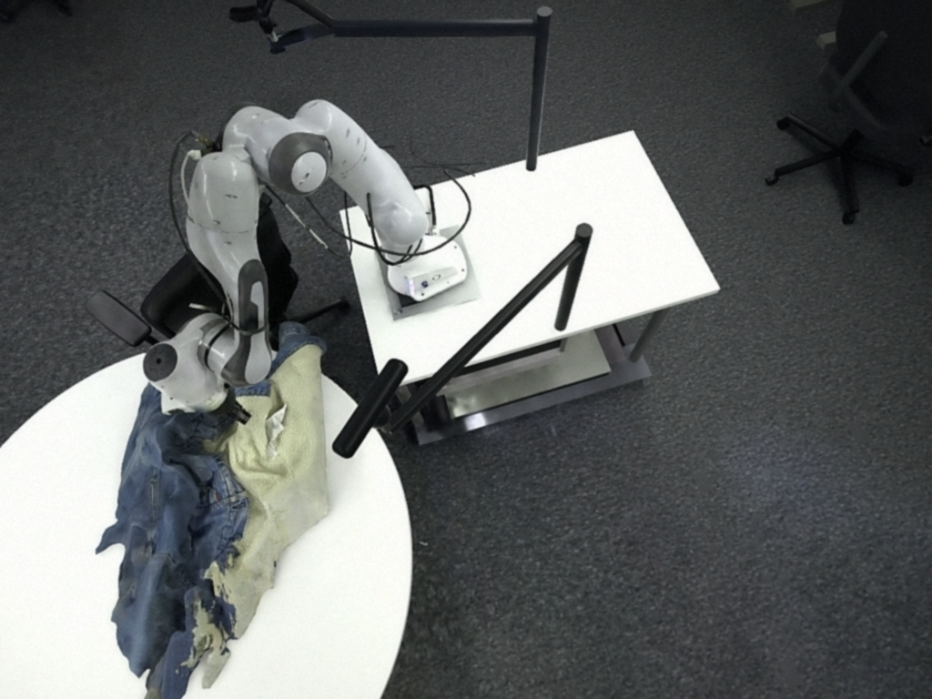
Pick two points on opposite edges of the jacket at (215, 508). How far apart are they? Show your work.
Real size ≈ 46.4 cm
Edges: (121, 481), (301, 534)
Size in pixels = √((301 − 121)² + (534 − 481)²) = 188 px
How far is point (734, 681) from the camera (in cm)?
176.8
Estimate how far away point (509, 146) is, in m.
2.707
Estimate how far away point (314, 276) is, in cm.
246.6
